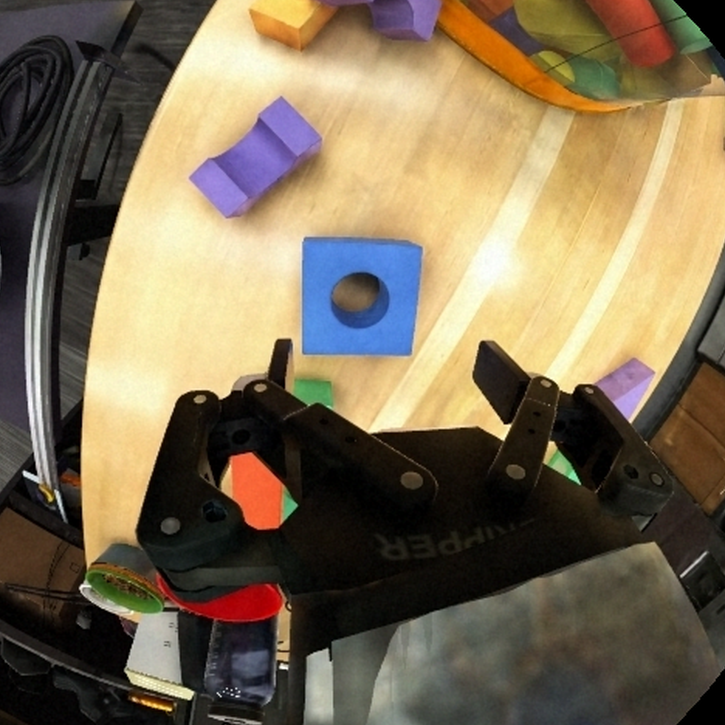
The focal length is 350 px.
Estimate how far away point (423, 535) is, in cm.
6.3
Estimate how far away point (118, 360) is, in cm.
27.9
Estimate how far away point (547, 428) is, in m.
0.080
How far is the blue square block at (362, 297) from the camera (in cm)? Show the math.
Real size ≈ 7.8 cm
Opposite edges: (362, 237), (362, 354)
Size in pixels = 354 − 237 = 117 px
Depth = focal length × real size ÷ size in pixels = 350 × 7.8 ÷ 117 = 23.3 cm
